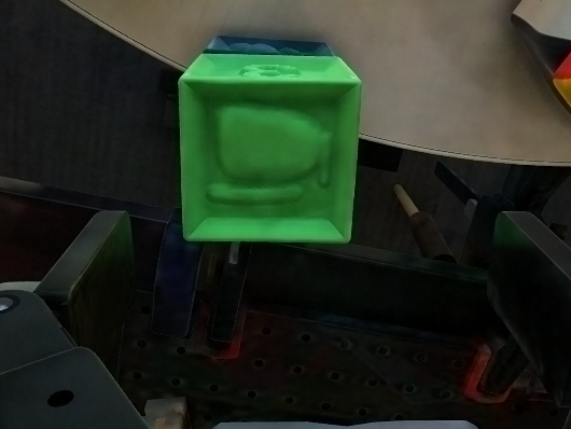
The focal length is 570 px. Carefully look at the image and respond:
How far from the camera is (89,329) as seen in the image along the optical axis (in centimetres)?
9.7

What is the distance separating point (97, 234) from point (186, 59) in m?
0.179

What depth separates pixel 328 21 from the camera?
264mm

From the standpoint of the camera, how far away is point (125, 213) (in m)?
0.119

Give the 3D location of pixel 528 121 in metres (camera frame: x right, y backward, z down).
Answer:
(0.122, -0.286, -0.047)

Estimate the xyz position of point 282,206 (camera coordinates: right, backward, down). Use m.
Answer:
(-0.001, -0.185, -0.003)

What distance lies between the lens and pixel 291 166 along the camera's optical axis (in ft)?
0.581

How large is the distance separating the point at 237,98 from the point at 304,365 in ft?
0.795

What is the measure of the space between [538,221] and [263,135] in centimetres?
8.5

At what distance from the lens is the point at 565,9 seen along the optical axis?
20.8 centimetres

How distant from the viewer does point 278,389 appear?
379 mm

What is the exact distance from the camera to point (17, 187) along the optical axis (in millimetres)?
344

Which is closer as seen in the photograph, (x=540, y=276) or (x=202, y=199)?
(x=540, y=276)

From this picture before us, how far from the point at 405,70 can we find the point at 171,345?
0.724ft

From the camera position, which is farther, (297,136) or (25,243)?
(25,243)

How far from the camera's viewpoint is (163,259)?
0.296 meters

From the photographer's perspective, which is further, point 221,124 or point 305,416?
point 305,416
